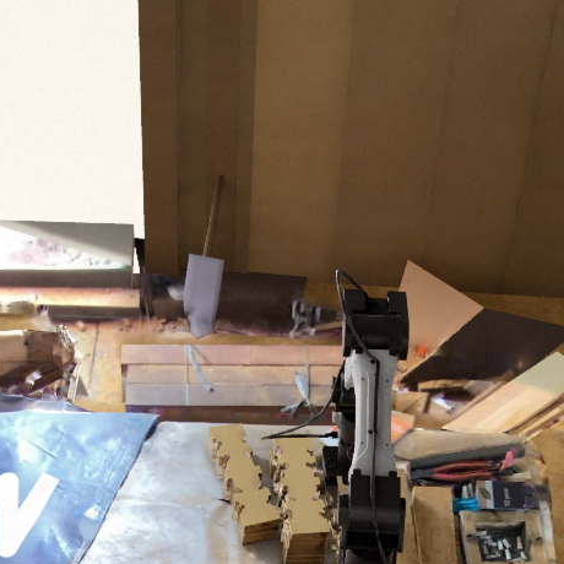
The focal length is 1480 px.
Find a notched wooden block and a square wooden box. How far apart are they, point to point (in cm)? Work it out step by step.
Notched wooden block: pixel (309, 515), depth ≈ 250.5 cm
Square wooden box: pixel (497, 524), depth ≈ 256.4 cm
Offset across the image ≈ 33.1 cm
Depth offset = 256.4 − 250.5 = 5.9 cm
Distance = √(offset across the image² + depth offset²) = √(33.1² + 5.9²) = 33.6 cm
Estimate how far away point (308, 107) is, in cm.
310.9
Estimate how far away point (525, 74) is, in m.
2.980
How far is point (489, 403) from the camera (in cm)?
286.1
